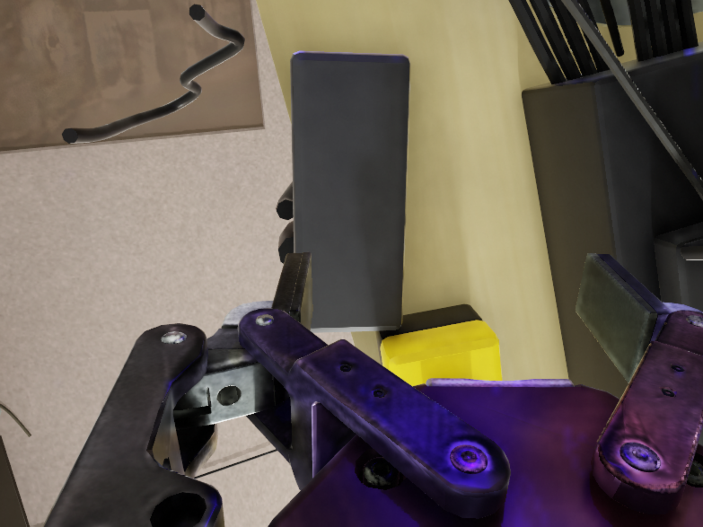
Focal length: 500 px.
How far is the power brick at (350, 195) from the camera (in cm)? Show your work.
Actual span ≈ 15.7 cm
Edges: (350, 52), (350, 332)
Span in the image = 332 - 52 = 280 px
Distance = focal length × actual span / span in the image = 500 × 15.7 / 280 = 28.0 cm
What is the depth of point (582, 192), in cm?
26.6
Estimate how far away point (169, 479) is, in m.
0.073
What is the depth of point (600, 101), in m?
0.231
